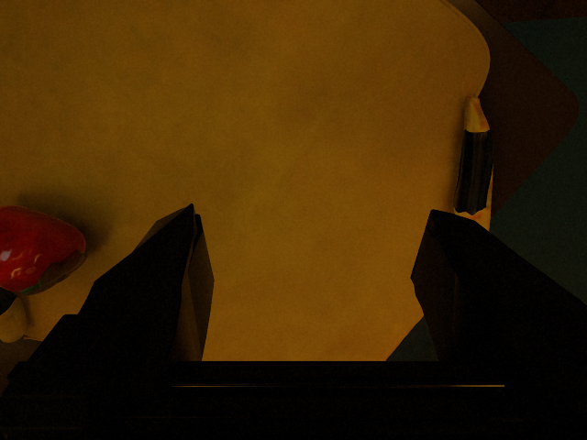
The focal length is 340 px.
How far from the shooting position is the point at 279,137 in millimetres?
182

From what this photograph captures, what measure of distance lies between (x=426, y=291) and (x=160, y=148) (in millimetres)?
151

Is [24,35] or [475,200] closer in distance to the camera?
[24,35]

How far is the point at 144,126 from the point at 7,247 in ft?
0.274

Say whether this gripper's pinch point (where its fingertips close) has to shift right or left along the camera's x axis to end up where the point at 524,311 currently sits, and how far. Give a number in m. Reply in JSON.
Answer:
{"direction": "right", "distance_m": 0.031}

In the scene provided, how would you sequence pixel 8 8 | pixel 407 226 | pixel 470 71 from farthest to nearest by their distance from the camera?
1. pixel 407 226
2. pixel 470 71
3. pixel 8 8

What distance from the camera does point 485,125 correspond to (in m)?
0.182

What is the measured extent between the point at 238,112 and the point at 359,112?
6.4cm

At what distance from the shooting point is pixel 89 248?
0.650 feet

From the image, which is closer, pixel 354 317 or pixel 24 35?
pixel 24 35

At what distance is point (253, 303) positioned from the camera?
0.749ft

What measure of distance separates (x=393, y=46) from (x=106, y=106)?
14.5 centimetres

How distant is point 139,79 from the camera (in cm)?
16.3

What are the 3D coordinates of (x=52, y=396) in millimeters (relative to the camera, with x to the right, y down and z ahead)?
(-30, 22, 41)

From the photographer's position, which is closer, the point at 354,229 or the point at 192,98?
the point at 192,98

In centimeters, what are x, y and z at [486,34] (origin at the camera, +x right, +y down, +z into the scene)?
(9.9, -9.6, 17.4)

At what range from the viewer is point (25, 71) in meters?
0.156

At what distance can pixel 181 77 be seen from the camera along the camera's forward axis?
0.165 meters

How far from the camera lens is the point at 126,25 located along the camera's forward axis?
153mm

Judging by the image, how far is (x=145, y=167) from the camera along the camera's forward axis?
181 mm

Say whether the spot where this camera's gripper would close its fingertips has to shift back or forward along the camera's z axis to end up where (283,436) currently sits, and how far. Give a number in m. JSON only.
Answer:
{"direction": "back", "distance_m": 0.039}

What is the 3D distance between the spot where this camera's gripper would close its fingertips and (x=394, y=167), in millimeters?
125

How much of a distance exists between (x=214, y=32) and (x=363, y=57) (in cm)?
7.4

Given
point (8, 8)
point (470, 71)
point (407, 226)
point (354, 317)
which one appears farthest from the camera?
point (354, 317)

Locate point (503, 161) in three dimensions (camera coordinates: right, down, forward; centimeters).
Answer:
(12.8, -3.6, 20.6)

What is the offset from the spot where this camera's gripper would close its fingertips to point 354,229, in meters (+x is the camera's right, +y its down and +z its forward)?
(0.032, -0.001, 0.121)

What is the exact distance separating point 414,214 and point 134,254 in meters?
0.181
